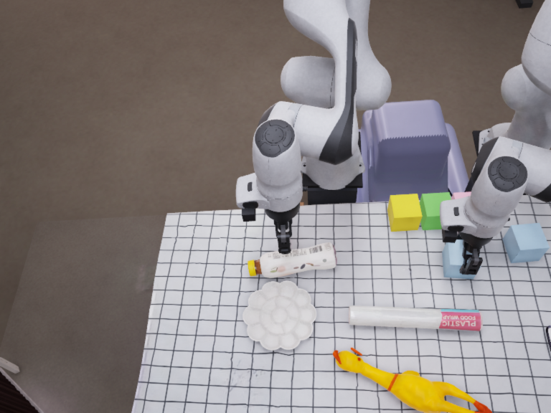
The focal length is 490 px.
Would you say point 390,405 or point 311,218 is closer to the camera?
point 390,405

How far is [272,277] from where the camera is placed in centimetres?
122.7

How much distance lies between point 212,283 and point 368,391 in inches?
18.04

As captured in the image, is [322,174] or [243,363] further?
[322,174]

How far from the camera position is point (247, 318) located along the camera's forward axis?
1.20m

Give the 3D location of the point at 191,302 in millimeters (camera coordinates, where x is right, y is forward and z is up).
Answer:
(-212, 1238, -242)

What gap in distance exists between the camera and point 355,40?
2.858 ft

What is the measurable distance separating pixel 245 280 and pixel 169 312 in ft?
0.67

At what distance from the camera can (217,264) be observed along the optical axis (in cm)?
129.1

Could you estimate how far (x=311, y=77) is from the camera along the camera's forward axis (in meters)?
1.11

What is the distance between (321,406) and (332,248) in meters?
0.36

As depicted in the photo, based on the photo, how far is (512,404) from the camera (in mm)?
1052

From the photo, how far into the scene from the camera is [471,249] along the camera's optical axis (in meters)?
1.08

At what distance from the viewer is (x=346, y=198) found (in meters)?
1.42

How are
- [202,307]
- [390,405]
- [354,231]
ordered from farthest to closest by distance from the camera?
1. [354,231]
2. [202,307]
3. [390,405]

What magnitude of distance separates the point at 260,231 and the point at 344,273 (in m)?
0.26

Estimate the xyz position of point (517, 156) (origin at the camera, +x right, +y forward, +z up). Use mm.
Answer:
(464, 944, 95)
